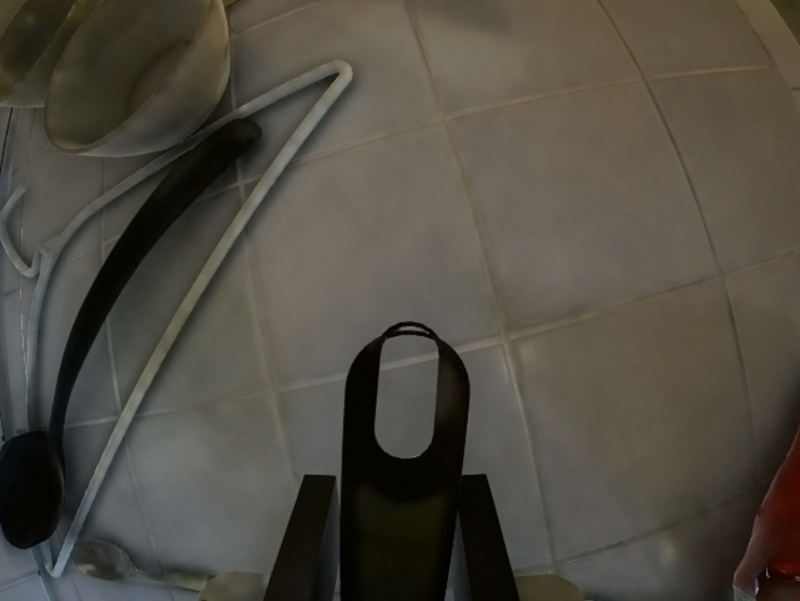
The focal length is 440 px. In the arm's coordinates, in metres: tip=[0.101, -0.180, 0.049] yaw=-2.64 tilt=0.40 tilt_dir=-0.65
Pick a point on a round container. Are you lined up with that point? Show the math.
Round container: pixel (144, 34)
Going straight down, the gripper lands at: (435, 431)
Error right in the image ~ -0.191 m
Error up in the image ~ 0.245 m
Image right, in the arm's axes = (cos(yaw), sin(yaw)) = (cos(-2.64), sin(-2.64)) = (-0.877, -0.481)
Image up, in the arm's axes = (-sin(yaw), cos(yaw)) = (0.481, -0.877)
Move = error right * image right + error up * image up = -0.191 * (-0.877, -0.481) + 0.245 * (0.481, -0.877) = (0.285, -0.123) m
New position = tip + move = (0.101, -0.180) + (0.285, -0.123) = (0.386, -0.303) m
Distance to move = sqrt(0.285**2 + (-0.123)**2) = 0.310 m
Lined up (within 0.02 m)? 0.310 >= 0.02, so no
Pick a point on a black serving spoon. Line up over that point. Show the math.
Black serving spoon: pixel (34, 491)
Going straight down, the gripper lands at: (435, 431)
Error right in the image ~ -0.285 m
Error up in the image ~ -0.076 m
Image right, in the arm's axes = (cos(yaw), sin(yaw)) = (cos(-2.64), sin(-2.64)) = (-0.877, -0.481)
Image up, in the arm's axes = (-sin(yaw), cos(yaw)) = (0.481, -0.877)
Move = error right * image right + error up * image up = -0.285 * (-0.877, -0.481) + (-0.076) * (0.481, -0.877) = (0.213, 0.204) m
New position = tip + move = (0.101, -0.180) + (0.213, 0.204) = (0.314, 0.024) m
Distance to move = sqrt(0.213**2 + 0.204**2) = 0.295 m
Lined up before the move (within 0.02 m)? 0.295 >= 0.02, so no
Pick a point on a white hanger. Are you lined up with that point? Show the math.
White hanger: pixel (46, 264)
Going straight down, the gripper lands at: (435, 431)
Error right in the image ~ -0.266 m
Error up in the image ~ 0.089 m
Image right, in the arm's axes = (cos(yaw), sin(yaw)) = (cos(-2.64), sin(-2.64)) = (-0.877, -0.481)
Image up, in the arm's axes = (-sin(yaw), cos(yaw)) = (0.481, -0.877)
Move = error right * image right + error up * image up = -0.266 * (-0.877, -0.481) + 0.089 * (0.481, -0.877) = (0.276, 0.050) m
New position = tip + move = (0.101, -0.180) + (0.276, 0.050) = (0.377, -0.130) m
Distance to move = sqrt(0.276**2 + 0.050**2) = 0.280 m
Lined up (within 0.02 m)? 0.280 >= 0.02, so no
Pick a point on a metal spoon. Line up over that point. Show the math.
Metal spoon: pixel (119, 565)
Going straight down, the gripper lands at: (435, 431)
Error right in the image ~ -0.202 m
Error up in the image ~ -0.110 m
Image right, in the arm's axes = (cos(yaw), sin(yaw)) = (cos(-2.64), sin(-2.64)) = (-0.877, -0.481)
Image up, in the arm's axes = (-sin(yaw), cos(yaw)) = (0.481, -0.877)
Move = error right * image right + error up * image up = -0.202 * (-0.877, -0.481) + (-0.110) * (0.481, -0.877) = (0.124, 0.194) m
New position = tip + move = (0.101, -0.180) + (0.124, 0.194) = (0.225, 0.014) m
Distance to move = sqrt(0.124**2 + 0.194**2) = 0.230 m
Lined up before the move (within 0.02 m)? 0.230 >= 0.02, so no
